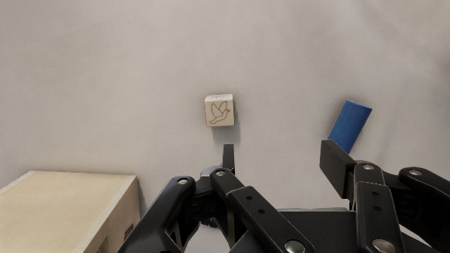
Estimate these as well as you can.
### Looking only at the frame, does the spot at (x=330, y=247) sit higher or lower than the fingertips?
lower

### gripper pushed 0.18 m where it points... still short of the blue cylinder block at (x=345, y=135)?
nope

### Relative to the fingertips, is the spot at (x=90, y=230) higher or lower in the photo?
lower

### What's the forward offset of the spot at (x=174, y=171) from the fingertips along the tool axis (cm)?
12.2 cm

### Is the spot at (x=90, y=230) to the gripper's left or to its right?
left

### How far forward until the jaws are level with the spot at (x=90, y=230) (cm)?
2.0 cm

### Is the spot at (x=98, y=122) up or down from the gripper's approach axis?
down

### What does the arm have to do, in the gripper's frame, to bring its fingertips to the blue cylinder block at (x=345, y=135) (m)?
right by 0.096 m / down by 0.024 m / forward by 0.096 m

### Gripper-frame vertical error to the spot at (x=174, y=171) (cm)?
down by 8.6 cm

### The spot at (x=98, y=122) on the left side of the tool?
yep

